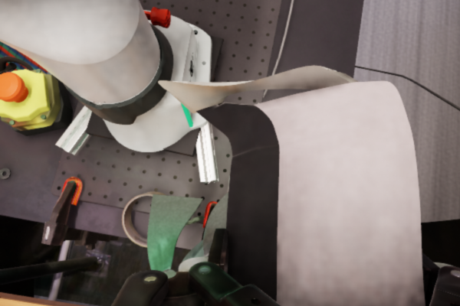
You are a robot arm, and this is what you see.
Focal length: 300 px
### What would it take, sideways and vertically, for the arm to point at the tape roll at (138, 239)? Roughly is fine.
That's 19 centimetres to the left and 13 centimetres down.

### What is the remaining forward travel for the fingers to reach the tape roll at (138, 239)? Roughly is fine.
27 centimetres along the approach axis.

